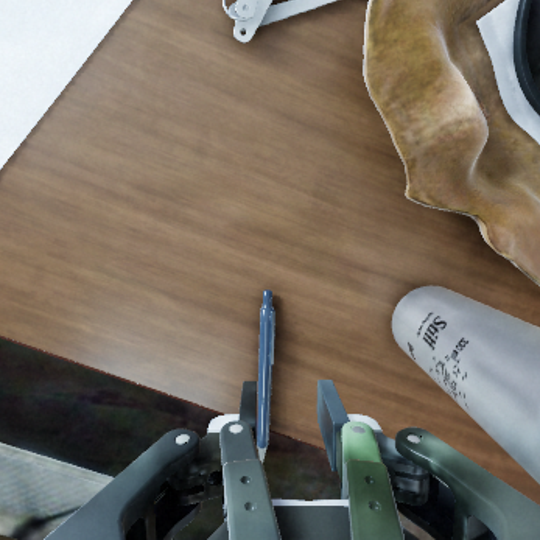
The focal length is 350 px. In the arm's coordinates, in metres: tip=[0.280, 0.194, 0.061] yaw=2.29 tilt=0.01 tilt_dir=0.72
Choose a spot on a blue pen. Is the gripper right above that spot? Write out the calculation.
Blue pen: pixel (265, 332)
Going straight down, the gripper lands at: (278, 333)
Offset right in the picture ≈ -0.010 m
Offset up in the picture ≈ 0.005 m
Picture right, in the arm's axes = (cos(yaw), sin(yaw)) = (cos(2.29), sin(2.29)) = (-0.659, 0.752)
Picture up, in the arm's axes = (-sin(yaw), cos(yaw)) = (-0.752, -0.659)
Move = offset right · picture right + offset up · picture up = -0.010 · (-0.659, 0.752) + 0.005 · (-0.752, -0.659) = (0.003, -0.011) m
Goal = tip + move = (0.280, 0.194) + (0.003, -0.011) = (0.283, 0.183) m
Distance to move = √(0.003² + (-0.011)²) = 0.011 m
Lined up (within 0.02 m)? 0.011 < 0.02, so yes
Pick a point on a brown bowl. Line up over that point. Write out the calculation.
Brown bowl: pixel (427, 72)
Going straight down, the gripper lands at: (278, 333)
Offset right in the picture ≈ 0.075 m
Offset up in the picture ≈ 0.167 m
Picture right, in the arm's axes = (cos(yaw), sin(yaw)) = (cos(2.29), sin(2.29)) = (-0.659, 0.752)
Picture up, in the arm's axes = (-sin(yaw), cos(yaw)) = (-0.752, -0.659)
Move = offset right · picture right + offset up · picture up = 0.075 · (-0.659, 0.752) + 0.167 · (-0.752, -0.659) = (-0.175, -0.054) m
Goal = tip + move = (0.280, 0.194) + (-0.175, -0.054) = (0.105, 0.140) m
Distance to move = √((-0.175)² + (-0.054)²) = 0.183 m
Lined up before moving (within 0.02 m)? 0.183 ≥ 0.02, so no
